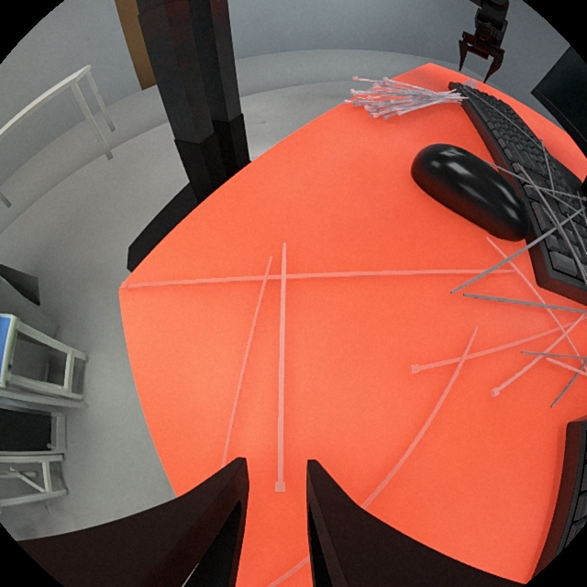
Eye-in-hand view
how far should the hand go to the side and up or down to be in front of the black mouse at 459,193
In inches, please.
4.7 in right, 4.8 in up
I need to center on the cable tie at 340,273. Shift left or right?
Right
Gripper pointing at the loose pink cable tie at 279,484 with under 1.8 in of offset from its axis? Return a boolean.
True
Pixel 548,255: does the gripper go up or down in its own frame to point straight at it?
Up
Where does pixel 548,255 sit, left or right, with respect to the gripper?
Right
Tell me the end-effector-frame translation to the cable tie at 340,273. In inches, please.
1.2 in right, 2.6 in up, 2.6 in forward
